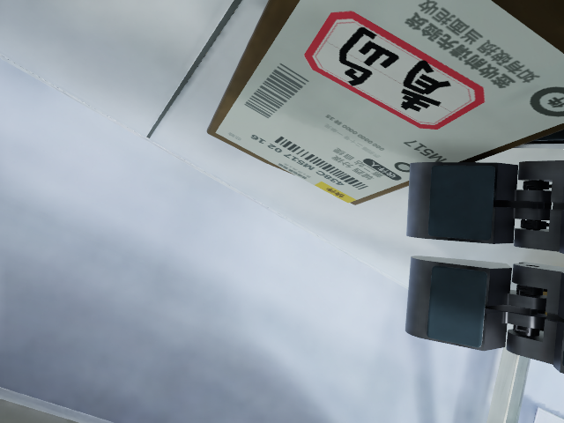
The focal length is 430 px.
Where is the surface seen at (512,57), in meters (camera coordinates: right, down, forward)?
(0.051, -0.034, 0.097)

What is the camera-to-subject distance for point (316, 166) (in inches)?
7.45

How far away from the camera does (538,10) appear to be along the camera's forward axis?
3.31 inches

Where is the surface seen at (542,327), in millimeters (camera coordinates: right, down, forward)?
(76, 34, 127)

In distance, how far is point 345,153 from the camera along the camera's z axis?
169 millimetres

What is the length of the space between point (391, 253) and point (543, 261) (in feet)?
0.603

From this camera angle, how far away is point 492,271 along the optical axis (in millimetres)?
126

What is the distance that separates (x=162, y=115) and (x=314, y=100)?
339mm

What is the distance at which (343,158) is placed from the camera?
0.567ft

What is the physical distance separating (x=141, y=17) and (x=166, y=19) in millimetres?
23

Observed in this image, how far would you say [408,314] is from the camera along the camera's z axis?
0.139 meters

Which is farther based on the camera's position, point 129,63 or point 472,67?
point 129,63

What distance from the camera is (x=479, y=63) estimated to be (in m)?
0.102

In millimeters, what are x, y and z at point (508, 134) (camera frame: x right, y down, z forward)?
(63, -22, 121)

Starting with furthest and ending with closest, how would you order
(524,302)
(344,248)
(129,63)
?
1. (344,248)
2. (129,63)
3. (524,302)

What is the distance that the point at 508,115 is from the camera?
0.114m

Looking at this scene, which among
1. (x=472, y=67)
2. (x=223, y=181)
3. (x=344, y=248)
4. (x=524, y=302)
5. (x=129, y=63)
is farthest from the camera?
(x=344, y=248)

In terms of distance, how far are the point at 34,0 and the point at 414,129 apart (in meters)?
0.342

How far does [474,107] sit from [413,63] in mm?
21

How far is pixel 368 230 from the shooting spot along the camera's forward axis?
519 millimetres

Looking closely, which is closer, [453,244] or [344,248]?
[453,244]

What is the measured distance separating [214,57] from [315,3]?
23.0 centimetres
